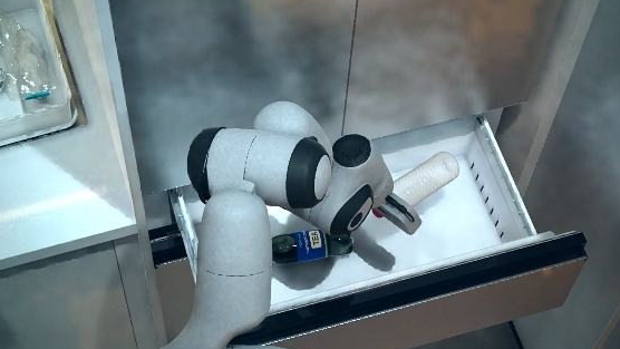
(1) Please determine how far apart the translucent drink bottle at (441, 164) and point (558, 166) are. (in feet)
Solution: 0.9 feet
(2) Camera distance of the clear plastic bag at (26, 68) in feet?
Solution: 8.0 feet
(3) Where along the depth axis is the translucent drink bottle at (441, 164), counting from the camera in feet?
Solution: 8.2 feet
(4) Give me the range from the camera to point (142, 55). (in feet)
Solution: 6.7 feet
